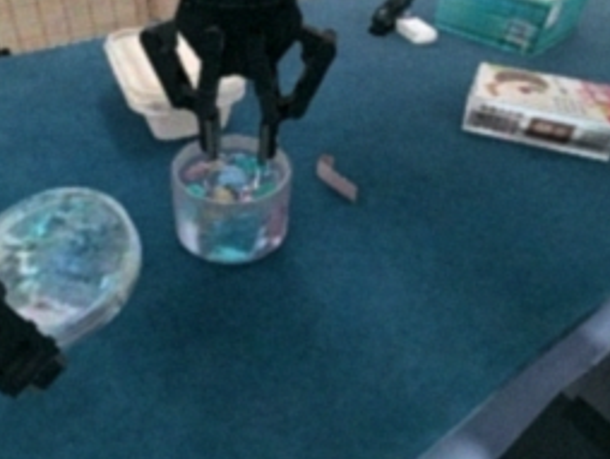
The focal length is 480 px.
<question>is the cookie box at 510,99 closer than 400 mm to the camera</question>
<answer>No</answer>
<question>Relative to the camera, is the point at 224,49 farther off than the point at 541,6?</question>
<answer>No</answer>
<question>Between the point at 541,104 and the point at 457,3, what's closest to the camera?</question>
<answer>The point at 541,104</answer>
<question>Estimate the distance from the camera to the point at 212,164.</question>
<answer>418 mm</answer>
